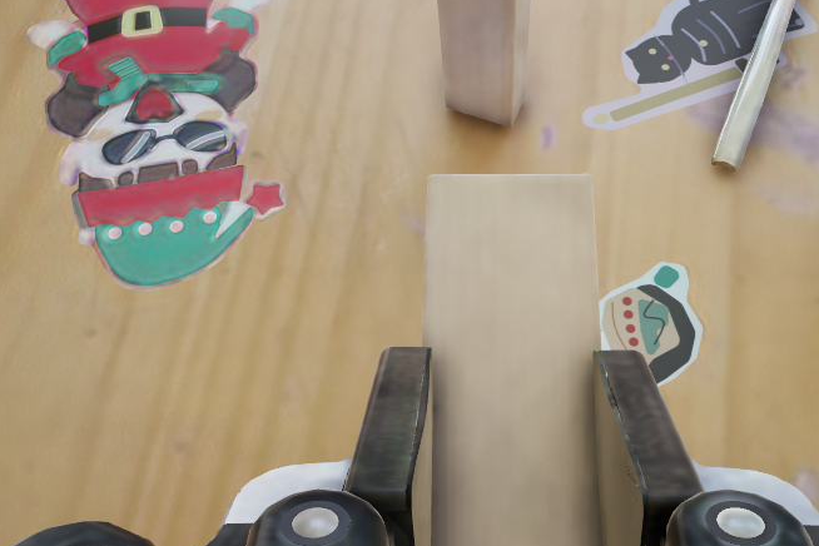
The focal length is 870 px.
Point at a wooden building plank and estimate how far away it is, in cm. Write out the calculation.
Pixel: (475, 38)
Edge pixels: (439, 30), (528, 30)
Size in the image = 528 - 439 = 89 px
Real size: about 2.7 cm
Depth = focal length * real size / size in the image = 870 * 2.7 / 89 = 26.4 cm
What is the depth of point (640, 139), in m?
0.294
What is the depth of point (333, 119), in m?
0.300
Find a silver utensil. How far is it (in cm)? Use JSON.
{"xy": [768, 54], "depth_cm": 29.7}
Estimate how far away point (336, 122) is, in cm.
29.9
